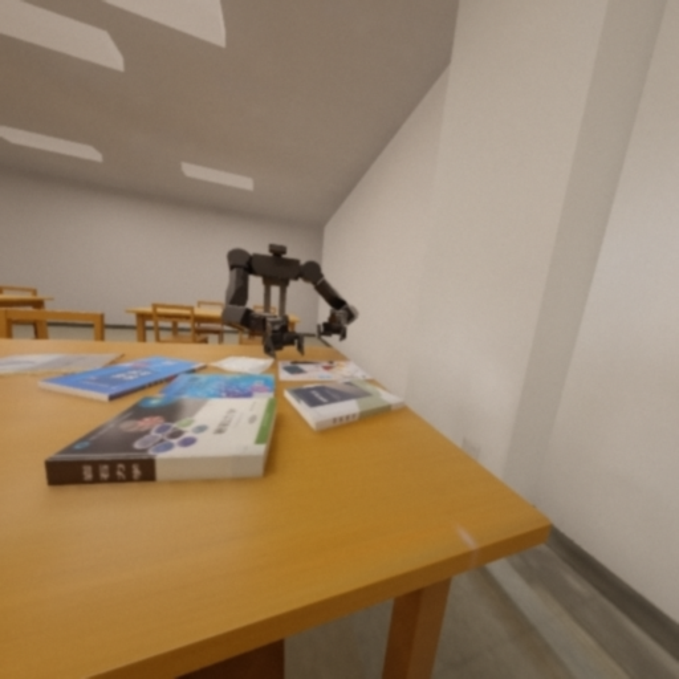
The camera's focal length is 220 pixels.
sensor-to-wooden chair at pixel column 7, row 332 distance - 106.0 centimetres.
the white printed envelope at pixel column 321, row 374 z-depth - 79.5 centimetres.
depth order the white packet at pixel column 249, row 366 vs the blue textbook at pixel column 133, row 375 - farther - The white packet.
Euclidean distance the white printed envelope at pixel column 321, row 374 to the white packet at pixel column 249, row 366 - 25.9 centimetres.
the spot at column 106, row 651 depth estimate - 15.9 centimetres.
the spot at column 385, row 394 range from camera - 62.0 centimetres.
the wooden chair at pixel column 7, row 332 / the blue textbook at pixel column 133, row 375 distance - 112.6 centimetres.
nearer item, the spot at column 80, row 450 vs the spot at column 37, row 675 - The spot at column 37, row 675.
